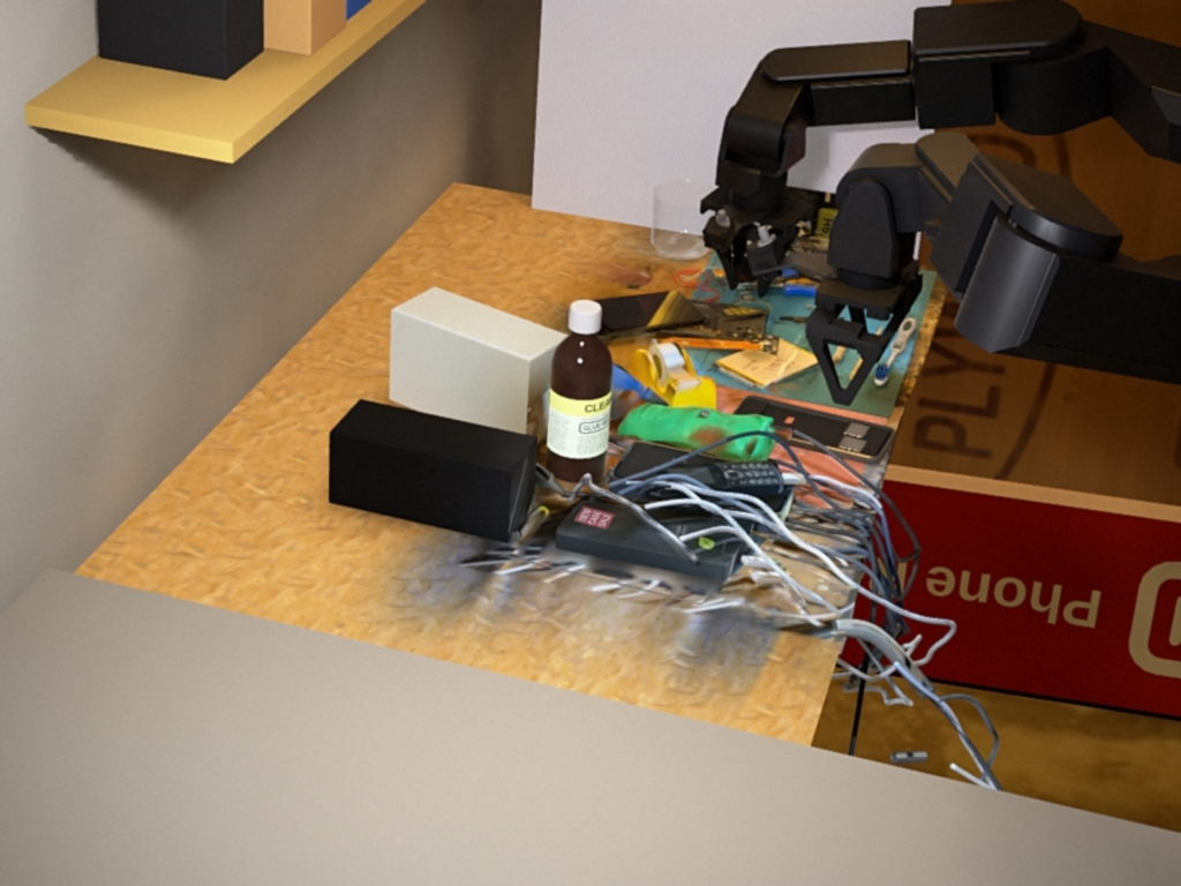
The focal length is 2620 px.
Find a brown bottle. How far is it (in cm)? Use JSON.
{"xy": [577, 378], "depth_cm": 232.6}
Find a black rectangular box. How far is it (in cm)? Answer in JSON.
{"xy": [374, 457], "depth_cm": 228.6}
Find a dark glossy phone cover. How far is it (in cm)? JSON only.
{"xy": [667, 312], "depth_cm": 268.2}
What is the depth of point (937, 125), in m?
2.63
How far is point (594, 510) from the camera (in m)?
2.31
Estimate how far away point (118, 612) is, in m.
2.10
